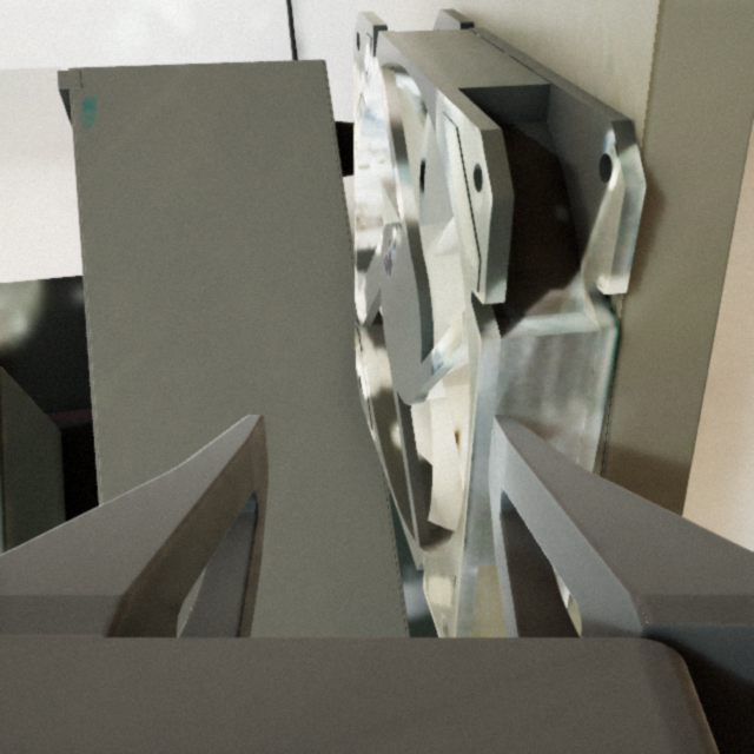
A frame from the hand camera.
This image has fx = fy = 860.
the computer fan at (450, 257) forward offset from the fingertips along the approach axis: 5.1 centimetres
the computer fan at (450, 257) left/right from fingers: right 1.6 centimetres
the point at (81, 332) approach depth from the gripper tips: 30.5 centimetres
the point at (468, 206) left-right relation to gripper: right
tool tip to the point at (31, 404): 29.6 centimetres
